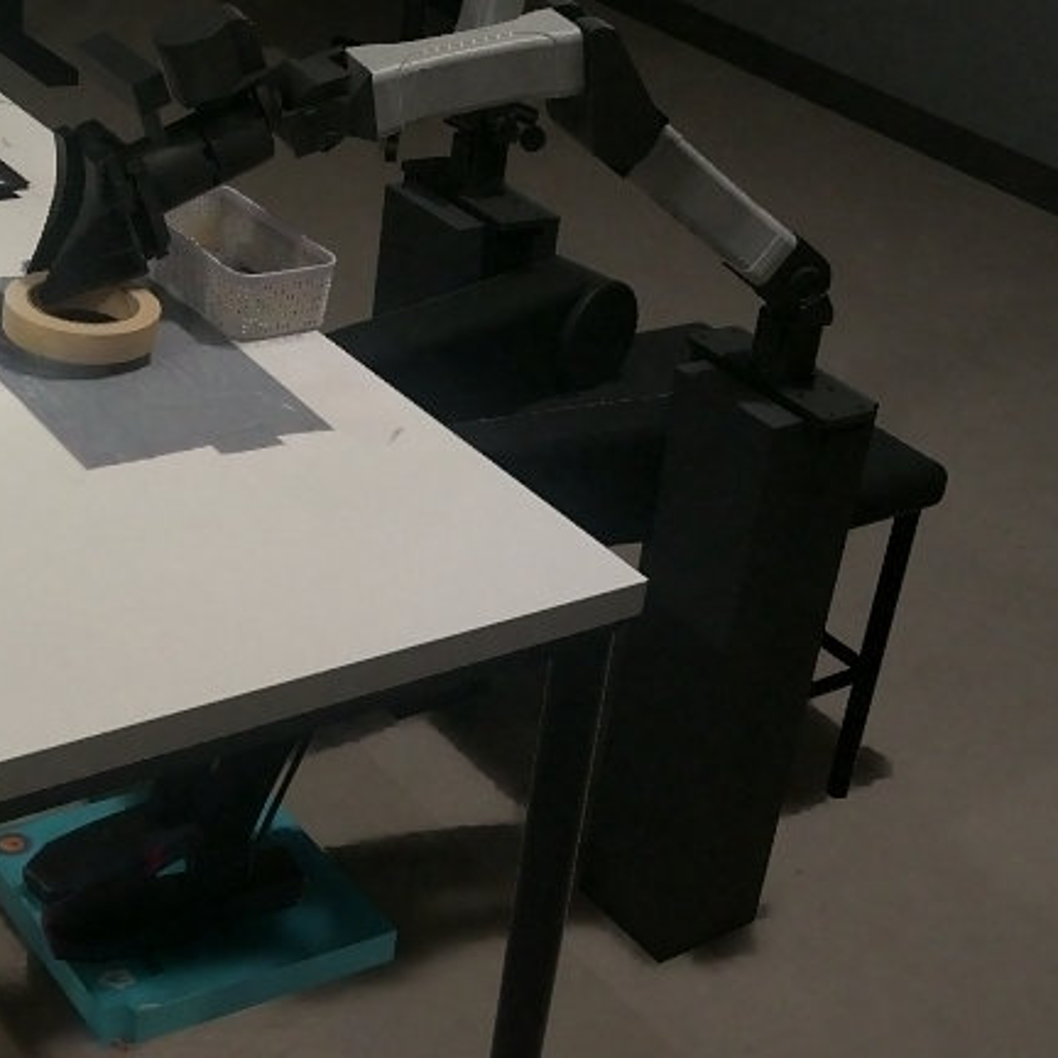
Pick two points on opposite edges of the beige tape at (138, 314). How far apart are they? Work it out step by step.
Physical span ≈ 10.9 cm
Opposite edges: (2, 311), (158, 329)
Span in pixels = sqrt((158 - 2)^2 + (329 - 311)^2) = 157 px
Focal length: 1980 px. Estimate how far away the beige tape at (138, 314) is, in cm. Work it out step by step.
Distance from the camera = focal length * physical span / span in pixels = 1980 * 10.9 / 157 = 137.5 cm
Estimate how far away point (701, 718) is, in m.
1.966
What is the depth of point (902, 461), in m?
2.206
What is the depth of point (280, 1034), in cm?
192.9
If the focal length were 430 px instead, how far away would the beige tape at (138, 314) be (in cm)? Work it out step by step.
Distance from the camera = focal length * physical span / span in pixels = 430 * 10.9 / 157 = 29.9 cm
